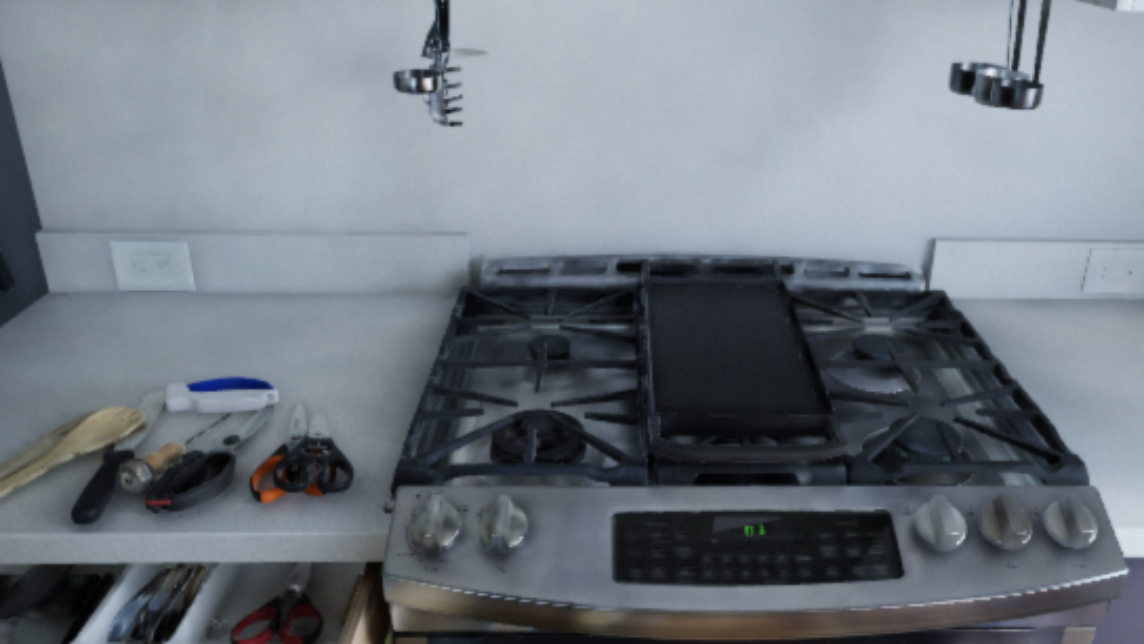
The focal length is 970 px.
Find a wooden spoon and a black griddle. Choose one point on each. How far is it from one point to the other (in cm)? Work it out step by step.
Wooden spoon: at (125, 421), depth ≈ 118.0 cm
Black griddle: at (699, 339), depth ≈ 130.0 cm
Offset across the image ≈ 71.2 cm
Depth offset = 130.0 - 118.0 = 12.0 cm
Straight-line distance = √(offset across the image² + depth offset²) = √(71.2² + 12.0²) = 72.2 cm
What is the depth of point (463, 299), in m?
1.48
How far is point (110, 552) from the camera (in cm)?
101.2
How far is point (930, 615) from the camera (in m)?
0.97
